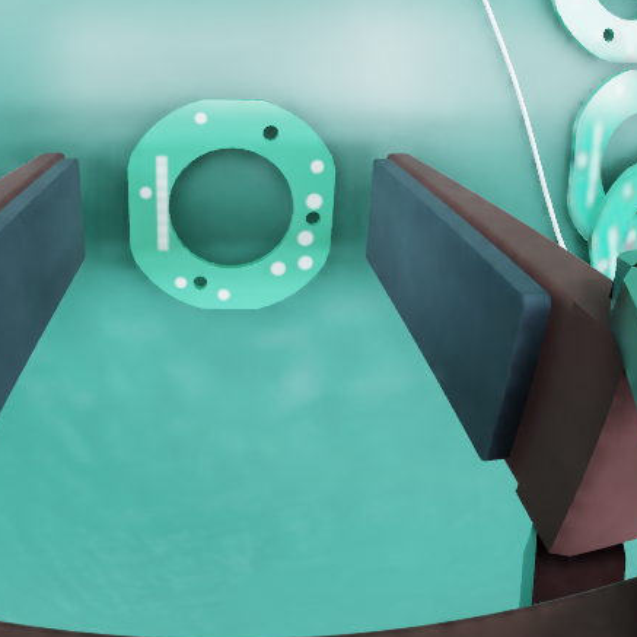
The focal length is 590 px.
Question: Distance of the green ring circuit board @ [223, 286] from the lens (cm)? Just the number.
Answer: 12.0

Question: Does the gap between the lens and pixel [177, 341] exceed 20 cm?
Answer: No.

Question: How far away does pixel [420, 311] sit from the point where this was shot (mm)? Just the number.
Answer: 82

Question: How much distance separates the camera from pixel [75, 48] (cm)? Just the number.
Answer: 9.5

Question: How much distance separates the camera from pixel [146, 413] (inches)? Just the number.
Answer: 5.3

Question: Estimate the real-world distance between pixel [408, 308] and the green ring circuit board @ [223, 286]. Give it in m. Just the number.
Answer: 0.046

